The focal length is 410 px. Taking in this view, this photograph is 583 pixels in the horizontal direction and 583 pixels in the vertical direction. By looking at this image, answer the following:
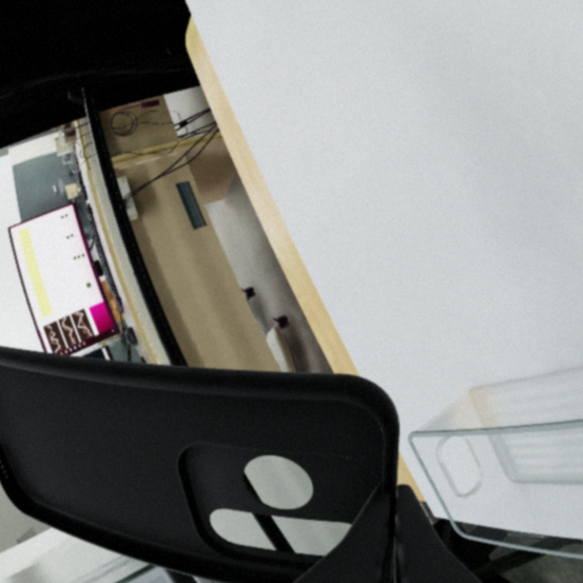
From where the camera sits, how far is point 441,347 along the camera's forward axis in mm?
306

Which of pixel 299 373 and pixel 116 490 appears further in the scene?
pixel 116 490

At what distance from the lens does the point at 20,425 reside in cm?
13.2

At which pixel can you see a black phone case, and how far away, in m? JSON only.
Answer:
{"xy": [171, 445], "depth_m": 0.111}

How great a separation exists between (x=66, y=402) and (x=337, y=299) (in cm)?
32.0

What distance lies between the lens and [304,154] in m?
0.378

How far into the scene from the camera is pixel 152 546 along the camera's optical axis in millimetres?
126

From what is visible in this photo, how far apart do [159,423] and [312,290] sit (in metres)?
0.395

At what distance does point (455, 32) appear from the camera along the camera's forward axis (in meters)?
0.199

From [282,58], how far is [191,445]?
364 millimetres

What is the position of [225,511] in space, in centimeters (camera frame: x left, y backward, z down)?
(25.1, -123.3, 72.4)

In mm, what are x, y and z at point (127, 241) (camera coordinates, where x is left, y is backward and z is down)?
(468, -1098, -139)

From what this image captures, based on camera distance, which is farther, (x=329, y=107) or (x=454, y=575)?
(x=329, y=107)

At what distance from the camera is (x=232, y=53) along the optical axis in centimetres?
43.4

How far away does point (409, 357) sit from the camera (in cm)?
34.5

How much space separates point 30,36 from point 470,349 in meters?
1.596

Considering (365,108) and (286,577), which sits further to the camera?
(365,108)

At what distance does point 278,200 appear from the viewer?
0.449 m
